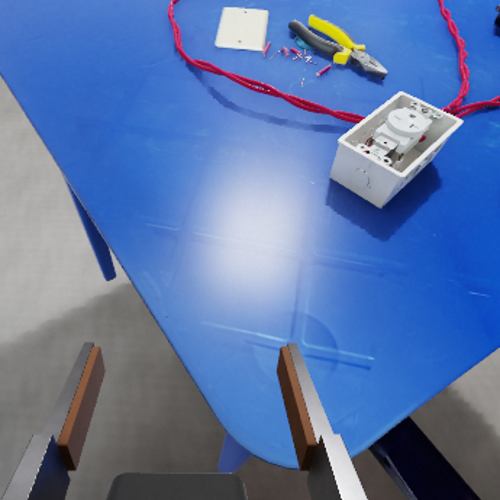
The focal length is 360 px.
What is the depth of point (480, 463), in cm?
93.5
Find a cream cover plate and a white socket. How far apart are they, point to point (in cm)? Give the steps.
Cream cover plate: pixel (235, 18), depth ≈ 53.0 cm
White socket: pixel (406, 121), depth ≈ 33.5 cm
Gap across the image ≈ 28.4 cm
Depth gap = 53.0 - 33.5 = 19.5 cm
Distance = sqrt(gap across the image^2 + depth gap^2) = sqrt(28.4^2 + 19.5^2) = 34.5 cm
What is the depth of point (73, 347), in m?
1.085
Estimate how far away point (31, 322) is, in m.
1.124
